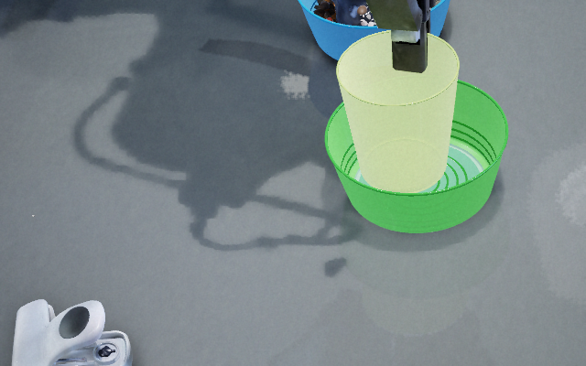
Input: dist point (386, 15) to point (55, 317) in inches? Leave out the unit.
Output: 10.7
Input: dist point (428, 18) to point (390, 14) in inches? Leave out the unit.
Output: 2.3
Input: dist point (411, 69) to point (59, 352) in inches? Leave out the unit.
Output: 11.3
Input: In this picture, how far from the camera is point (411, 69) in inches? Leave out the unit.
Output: 38.8
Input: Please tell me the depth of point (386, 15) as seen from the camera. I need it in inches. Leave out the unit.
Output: 36.5
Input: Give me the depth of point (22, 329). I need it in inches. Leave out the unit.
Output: 37.1
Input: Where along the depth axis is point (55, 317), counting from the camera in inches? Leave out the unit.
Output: 36.5
